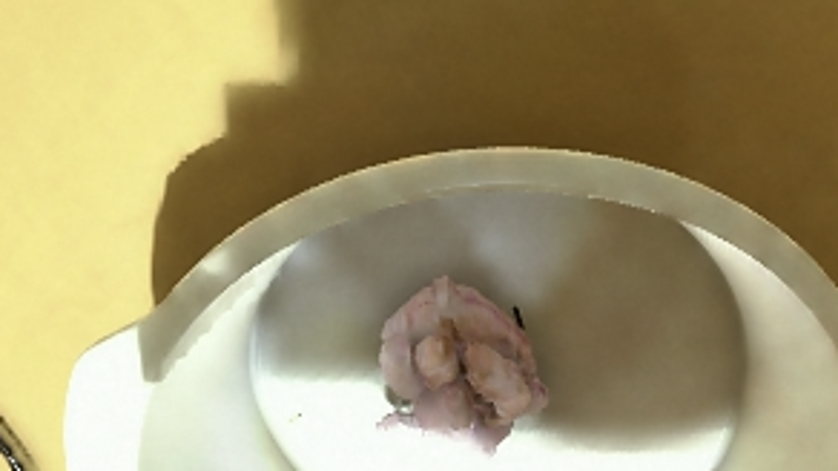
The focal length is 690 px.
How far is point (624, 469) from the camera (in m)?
0.245
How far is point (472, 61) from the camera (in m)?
0.209
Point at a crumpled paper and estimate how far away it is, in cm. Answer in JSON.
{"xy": [472, 354], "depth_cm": 19.8}
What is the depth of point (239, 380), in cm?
22.0
